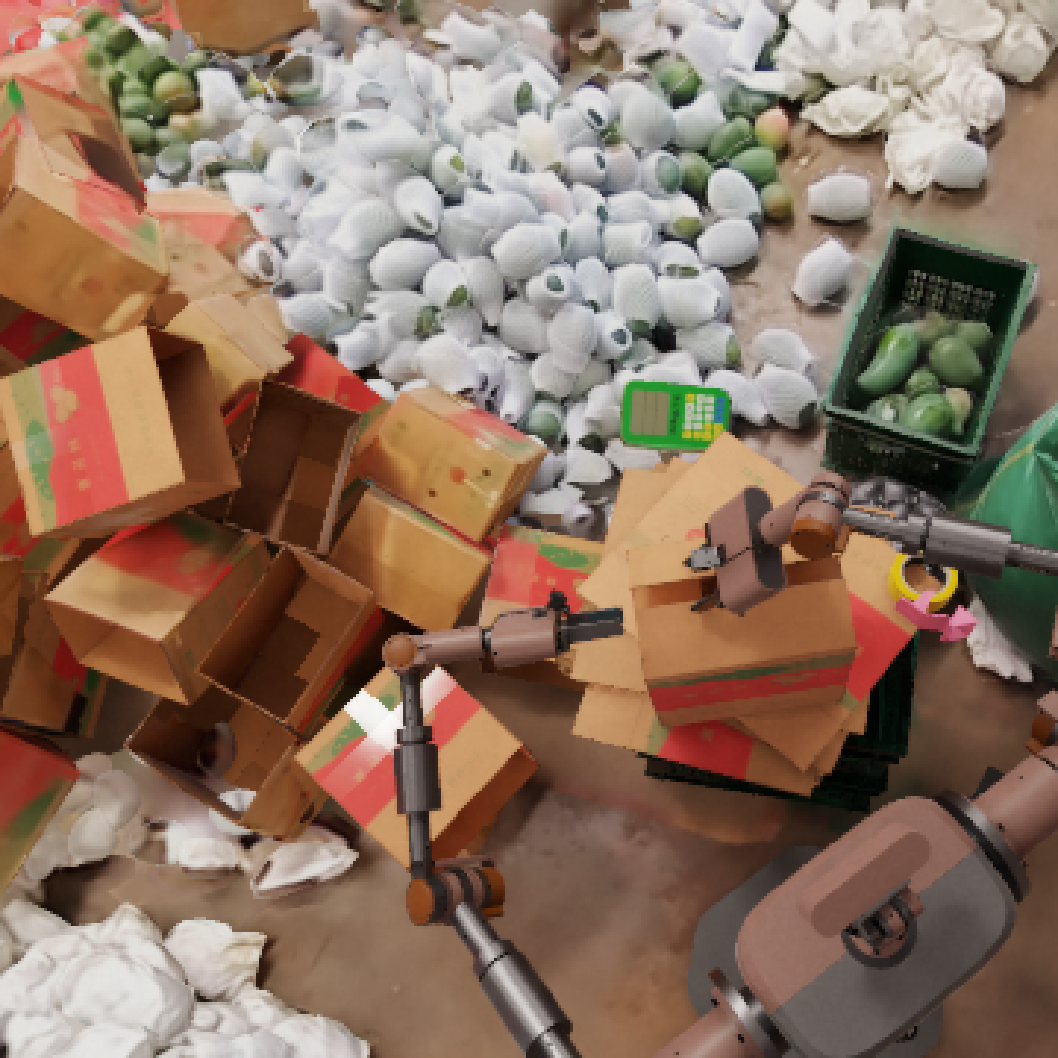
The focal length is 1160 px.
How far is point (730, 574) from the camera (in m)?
1.488
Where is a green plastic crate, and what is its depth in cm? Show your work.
Position in the image: (1009, 271)
Edge pixels: (849, 341), (999, 388)
Size in the image = √((999 - 849)² + (388 - 341)²) = 157 px
Physical size ≈ 35.3 cm
Distance from the camera = focal length × physical size / size in the image = 1160 × 35.3 / 157 = 260.8 cm
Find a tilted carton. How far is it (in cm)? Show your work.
Position in the image: (124, 465)
Edge pixels: (91, 344), (140, 522)
Size in the image = √((140 - 91)² + (522 - 344)²) = 185 px
Physical size ≈ 33.6 cm
Distance from the camera = focal length × physical size / size in the image = 1160 × 33.6 / 185 = 210.7 cm
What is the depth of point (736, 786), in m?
2.555
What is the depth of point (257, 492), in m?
2.560
